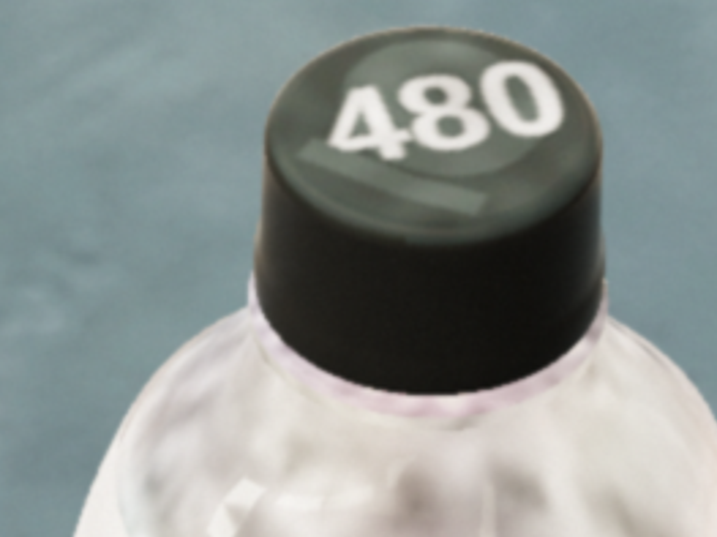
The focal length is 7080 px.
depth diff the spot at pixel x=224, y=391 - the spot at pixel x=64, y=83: -303 mm
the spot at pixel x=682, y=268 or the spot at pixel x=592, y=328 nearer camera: the spot at pixel x=592, y=328
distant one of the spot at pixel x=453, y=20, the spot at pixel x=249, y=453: the spot at pixel x=453, y=20
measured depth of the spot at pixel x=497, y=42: 624 mm
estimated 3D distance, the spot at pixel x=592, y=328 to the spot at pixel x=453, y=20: 325 mm
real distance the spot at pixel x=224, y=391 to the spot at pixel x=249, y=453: 8 mm
